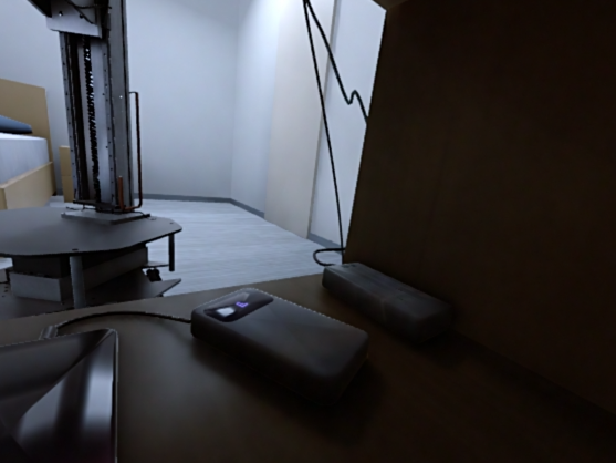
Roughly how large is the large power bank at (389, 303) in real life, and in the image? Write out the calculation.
True size ≈ 15.2 cm
Endpoints: (323, 270), (445, 331)
Size in pixels = √((445 − 323)² + (331 − 270)²) = 136 px
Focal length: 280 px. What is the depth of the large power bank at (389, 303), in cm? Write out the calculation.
Distance from the camera = focal length × true size ÷ size in pixels = 280 × 15.2 ÷ 136 = 31.3 cm
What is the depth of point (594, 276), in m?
0.210
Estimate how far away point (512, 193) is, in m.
0.249
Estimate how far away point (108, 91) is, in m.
0.826
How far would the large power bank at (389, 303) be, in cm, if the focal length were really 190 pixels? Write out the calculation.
Distance from the camera = focal length × true size ÷ size in pixels = 190 × 15.2 ÷ 136 = 21.2 cm
